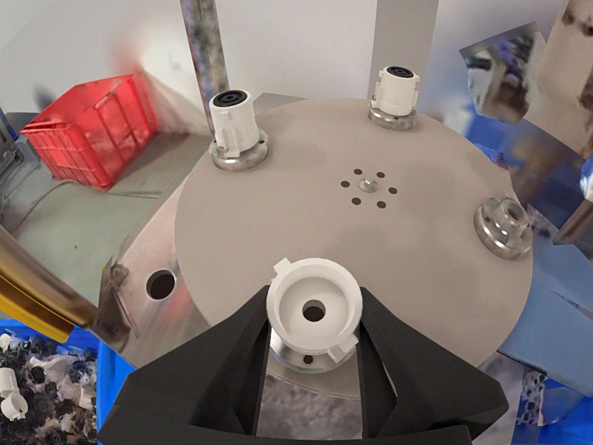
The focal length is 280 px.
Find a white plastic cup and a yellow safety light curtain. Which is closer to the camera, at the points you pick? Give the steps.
White plastic cup: pixel (289, 306), depth ≈ 11.2 cm
Yellow safety light curtain: pixel (18, 294), depth ≈ 15.9 cm
Compare the depths: 11.2 < 15.9
Closer: white plastic cup
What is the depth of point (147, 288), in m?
0.302
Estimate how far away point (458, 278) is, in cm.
16.1
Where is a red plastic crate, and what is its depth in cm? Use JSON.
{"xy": [85, 132], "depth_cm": 108.1}
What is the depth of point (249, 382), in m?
0.090
